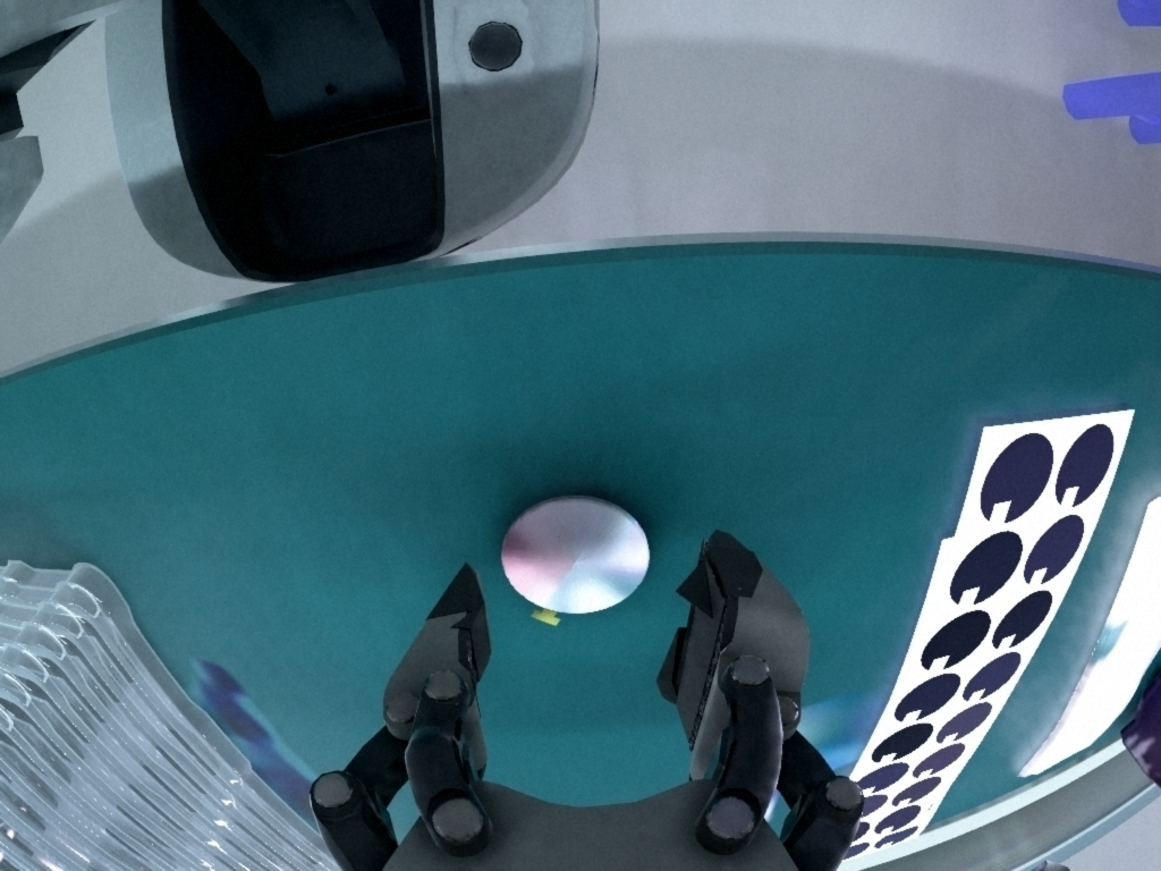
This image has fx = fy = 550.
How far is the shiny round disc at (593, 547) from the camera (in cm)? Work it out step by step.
True span ≈ 4.6 cm
Opposite edges: (506, 576), (643, 531)
Span in the image = √((643 - 506)² + (576 - 531)²) = 144 px
Depth = focal length · true span / span in the image = 550 · 4.6 / 144 = 17.6 cm
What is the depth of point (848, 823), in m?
0.07
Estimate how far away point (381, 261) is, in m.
0.57
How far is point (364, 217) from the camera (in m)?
0.59
